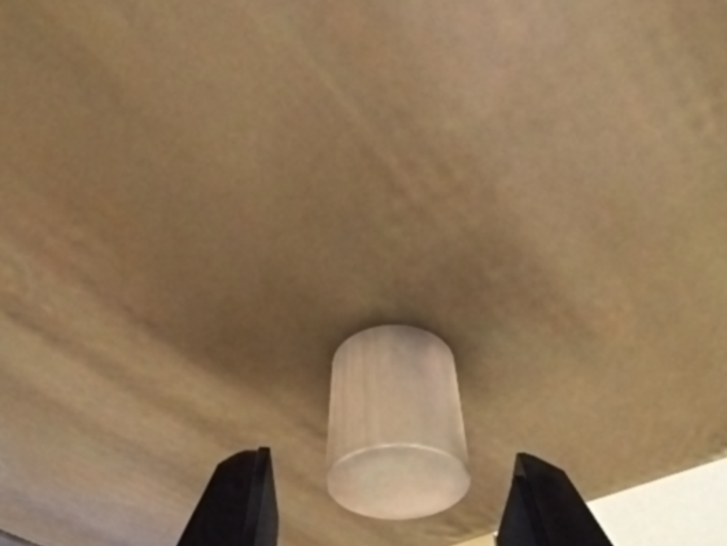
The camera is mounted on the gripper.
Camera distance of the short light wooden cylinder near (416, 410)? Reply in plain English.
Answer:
The estimated depth of the short light wooden cylinder near (416, 410) from the camera is 0.113 m.
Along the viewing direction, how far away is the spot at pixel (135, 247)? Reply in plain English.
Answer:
In this image, the depth of the spot at pixel (135, 247) is roughly 0.117 m.
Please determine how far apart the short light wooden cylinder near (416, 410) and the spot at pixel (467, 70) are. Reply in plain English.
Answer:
The short light wooden cylinder near (416, 410) and the spot at pixel (467, 70) sit about 0.063 m from each other.
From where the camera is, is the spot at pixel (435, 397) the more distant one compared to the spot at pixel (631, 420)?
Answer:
no
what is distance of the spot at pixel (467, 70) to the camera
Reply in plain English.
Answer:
The image puts the spot at pixel (467, 70) at a depth of 0.092 m.
